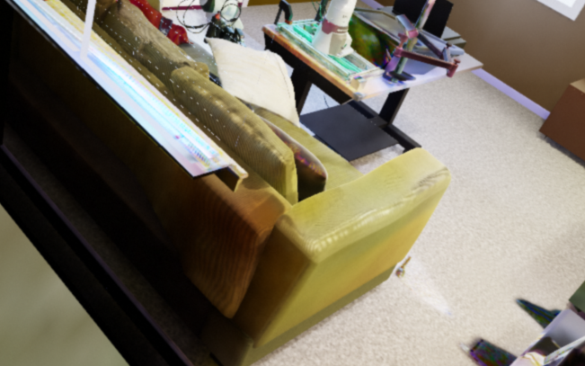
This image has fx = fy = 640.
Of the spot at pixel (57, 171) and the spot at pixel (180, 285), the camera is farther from the spot at pixel (57, 171).
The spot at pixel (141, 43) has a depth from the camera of 2.38 meters.
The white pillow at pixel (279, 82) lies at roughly 2.77 meters from the camera.
